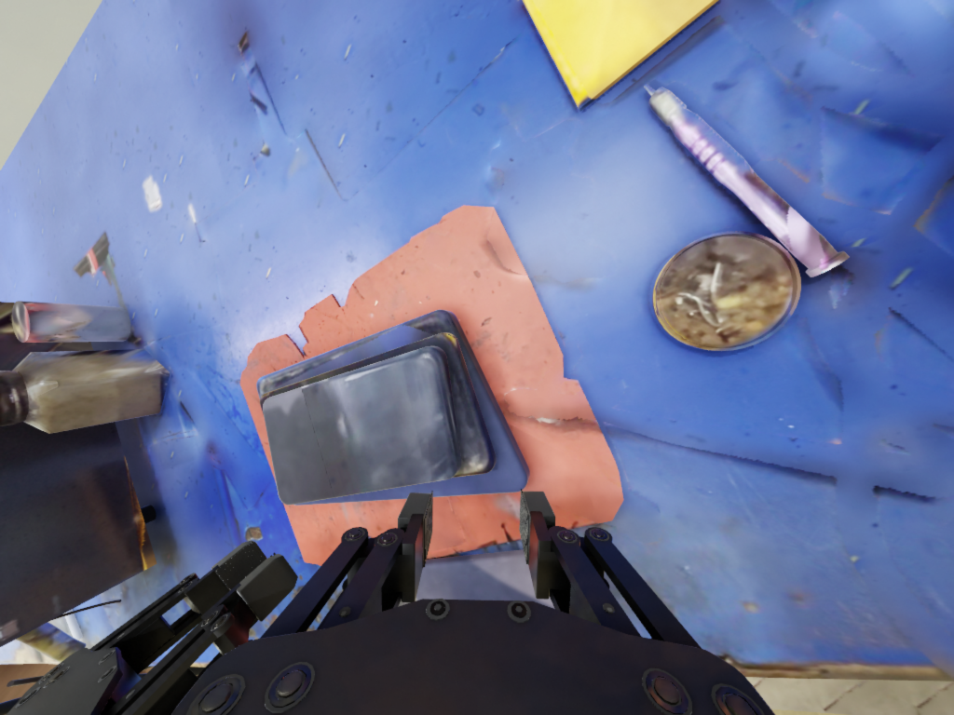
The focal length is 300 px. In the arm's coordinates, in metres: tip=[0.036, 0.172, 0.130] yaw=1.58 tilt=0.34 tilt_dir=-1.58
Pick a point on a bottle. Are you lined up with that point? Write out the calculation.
Bottle: pixel (69, 398)
Going straight down, the gripper lands at: (507, 459)
Offset right in the picture ≈ -0.349 m
Offset up in the picture ≈ 0.017 m
Picture right, in the arm's axes = (cos(yaw), sin(yaw)) = (cos(1.58), sin(1.58)) = (-0.009, 1.000)
Picture up, in the arm's axes = (-sin(yaw), cos(yaw)) = (-1.000, -0.009)
Move = offset right × picture right + offset up × picture up = -0.349 × (-0.009, 1.000) + 0.017 × (-1.000, -0.009) = (-0.014, -0.349) m
New position = tip + move = (0.036, 0.172) + (-0.014, -0.349) = (0.022, -0.177) m
Length of the move = √((-0.014)² + (-0.349)²) = 0.349 m
Lined up (within 0.02 m)? 0.349 ≥ 0.02, so no
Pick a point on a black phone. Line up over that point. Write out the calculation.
Black phone: pixel (355, 438)
Going straight down, the gripper lands at: (507, 459)
Offset right in the picture ≈ -0.088 m
Offset up in the picture ≈ 0.008 m
Picture right, in the arm's axes = (cos(yaw), sin(yaw)) = (cos(1.58), sin(1.58)) = (-0.009, 1.000)
Picture up, in the arm's axes = (-sin(yaw), cos(yaw)) = (-1.000, -0.009)
Move = offset right × picture right + offset up × picture up = -0.088 × (-0.009, 1.000) + 0.008 × (-1.000, -0.009) = (-0.007, -0.088) m
New position = tip + move = (0.036, 0.172) + (-0.007, -0.088) = (0.029, 0.084) m
Length of the move = √((-0.007)² + (-0.088)²) = 0.088 m
Lined up before the move (within 0.02 m)? 0.088 ≥ 0.02, so no
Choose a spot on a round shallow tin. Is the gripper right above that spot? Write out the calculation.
Round shallow tin: pixel (711, 311)
Going straight down, the gripper lands at: (507, 459)
Offset right in the picture ≈ 0.092 m
Offset up in the picture ≈ 0.079 m
Picture right, in the arm's axes = (cos(yaw), sin(yaw)) = (cos(1.58), sin(1.58)) = (-0.009, 1.000)
Picture up, in the arm's axes = (-sin(yaw), cos(yaw)) = (-1.000, -0.009)
Move = offset right × picture right + offset up × picture up = 0.092 × (-0.009, 1.000) + 0.079 × (-1.000, -0.009) = (-0.080, 0.091) m
New position = tip + move = (0.036, 0.172) + (-0.080, 0.091) = (-0.044, 0.263) m
Length of the move = √((-0.080)² + 0.091²) = 0.121 m
Lined up (within 0.02 m)? 0.121 ≥ 0.02, so no
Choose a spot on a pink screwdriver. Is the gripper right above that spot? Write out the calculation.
Pink screwdriver: pixel (736, 178)
Going straight down, the gripper lands at: (507, 459)
Offset right in the picture ≈ 0.097 m
Offset up in the picture ≈ 0.135 m
Picture right, in the arm's axes = (cos(yaw), sin(yaw)) = (cos(1.58), sin(1.58)) = (-0.009, 1.000)
Picture up, in the arm's axes = (-sin(yaw), cos(yaw)) = (-1.000, -0.009)
Move = offset right × picture right + offset up × picture up = 0.097 × (-0.009, 1.000) + 0.135 × (-1.000, -0.009) = (-0.136, 0.096) m
New position = tip + move = (0.036, 0.172) + (-0.136, 0.096) = (-0.100, 0.268) m
Length of the move = √((-0.136)² + 0.096²) = 0.166 m
Lined up (within 0.02 m)? 0.166 ≥ 0.02, so no
